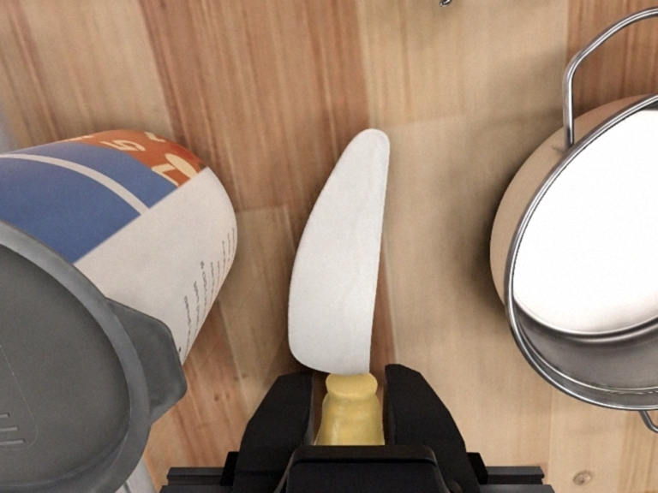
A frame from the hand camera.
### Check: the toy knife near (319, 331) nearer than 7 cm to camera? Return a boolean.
false

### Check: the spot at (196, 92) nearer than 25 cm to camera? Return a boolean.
true

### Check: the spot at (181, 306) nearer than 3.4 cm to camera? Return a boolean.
false

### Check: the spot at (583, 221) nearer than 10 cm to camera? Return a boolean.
false

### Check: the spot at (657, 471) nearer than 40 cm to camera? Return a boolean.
true

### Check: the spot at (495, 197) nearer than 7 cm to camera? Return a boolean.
false

